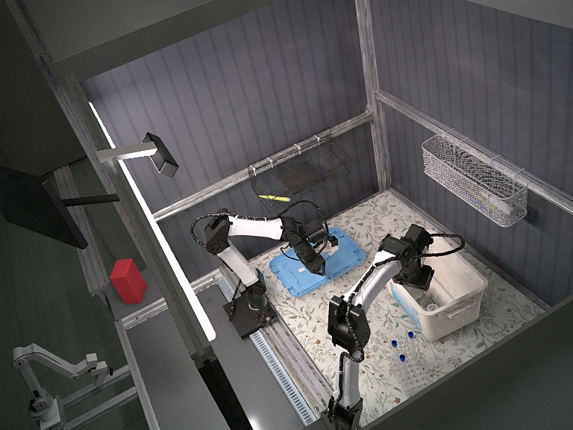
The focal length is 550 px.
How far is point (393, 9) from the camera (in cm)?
182.5
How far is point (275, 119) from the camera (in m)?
2.050
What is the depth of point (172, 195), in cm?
200.3
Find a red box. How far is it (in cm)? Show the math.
Position in the image: (126, 273)
Endpoints: (116, 260), (139, 302)
Size in the image = sqrt((139 - 116)^2 + (302 - 260)^2) = 48 px
Real size ≈ 19.1 cm
Depth = focal length * real size / size in the image = 550 * 19.1 / 48 = 218.9 cm
